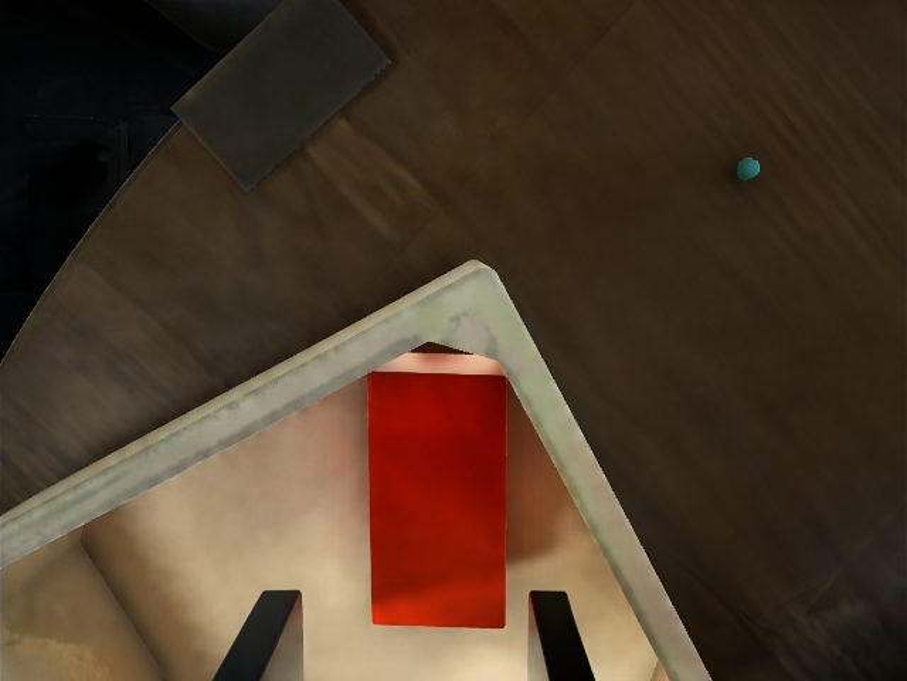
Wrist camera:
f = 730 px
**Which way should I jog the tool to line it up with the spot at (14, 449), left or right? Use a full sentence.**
The lateral correction needed for the spot at (14, 449) is to the left.

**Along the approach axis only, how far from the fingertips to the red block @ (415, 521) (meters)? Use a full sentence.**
Only counting the approach direction, the red block @ (415, 521) is forward of the fingertip plane by 0.022 meters.

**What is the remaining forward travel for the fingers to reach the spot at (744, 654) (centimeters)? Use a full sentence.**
Along the tool axis, the spot at (744, 654) sits beyond the tool tip by 5.7 centimeters.

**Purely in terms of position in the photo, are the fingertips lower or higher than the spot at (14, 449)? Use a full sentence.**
In the photo, the fingertips appear lower than the spot at (14, 449).

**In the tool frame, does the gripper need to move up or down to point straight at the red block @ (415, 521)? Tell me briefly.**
Move the gripper up.

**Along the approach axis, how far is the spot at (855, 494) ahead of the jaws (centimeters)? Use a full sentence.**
Moving straight along its axis, the tool tip reaches the level of the spot at (855, 494) after 5.8 centimeters.

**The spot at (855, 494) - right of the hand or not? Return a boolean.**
true

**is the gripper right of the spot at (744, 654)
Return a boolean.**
false

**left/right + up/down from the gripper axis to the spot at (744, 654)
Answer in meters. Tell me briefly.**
Shift 0.087 meters right and 0.040 meters down.

